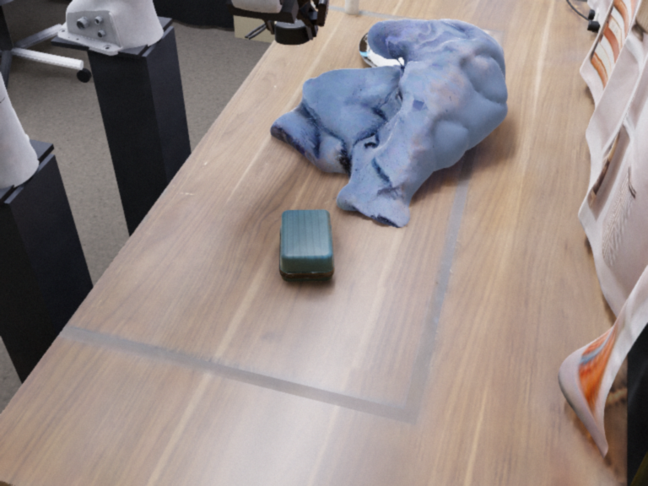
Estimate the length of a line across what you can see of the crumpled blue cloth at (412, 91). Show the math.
Real size: about 34.8 cm
Edge pixels: (337, 172), (474, 25)
Size in pixels = sqrt((474 - 337)^2 + (172 - 25)^2) = 201 px
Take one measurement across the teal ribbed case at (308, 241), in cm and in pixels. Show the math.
Real size: about 7.5 cm
Edge pixels: (280, 241), (332, 241)
Size in pixels = 332 - 280 = 52 px
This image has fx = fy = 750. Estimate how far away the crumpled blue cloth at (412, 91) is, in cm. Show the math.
Distance from the camera = focal length * real size / size in pixels = 750 * 34.8 / 201 = 129.9 cm
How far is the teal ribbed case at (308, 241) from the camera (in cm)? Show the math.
Distance from the camera = focal length * real size / size in pixels = 750 * 7.5 / 52 = 108.2 cm
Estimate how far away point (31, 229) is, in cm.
128.8
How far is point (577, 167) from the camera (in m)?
1.29
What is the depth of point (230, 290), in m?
1.07
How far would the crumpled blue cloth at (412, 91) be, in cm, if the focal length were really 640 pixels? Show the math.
Distance from the camera = focal length * real size / size in pixels = 640 * 34.8 / 201 = 110.8 cm
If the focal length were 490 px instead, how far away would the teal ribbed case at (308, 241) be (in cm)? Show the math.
Distance from the camera = focal length * real size / size in pixels = 490 * 7.5 / 52 = 70.7 cm
